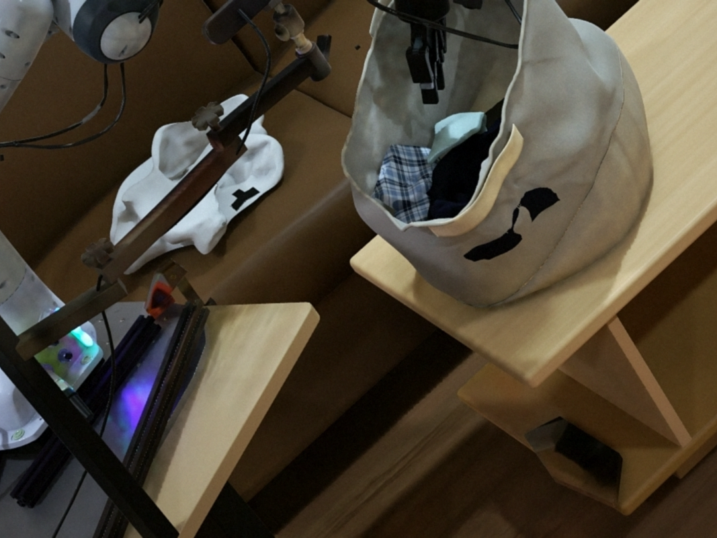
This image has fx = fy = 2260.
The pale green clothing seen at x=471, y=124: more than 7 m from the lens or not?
No.
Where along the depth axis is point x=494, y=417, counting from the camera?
I'd estimate 3.54 m.
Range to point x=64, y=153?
I'd say 3.97 m.
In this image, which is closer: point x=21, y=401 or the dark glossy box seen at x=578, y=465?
Should be point x=21, y=401.
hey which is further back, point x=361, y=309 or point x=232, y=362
It's point x=361, y=309.
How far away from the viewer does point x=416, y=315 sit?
Approximately 3.78 m.
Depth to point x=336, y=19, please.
4.03 m.
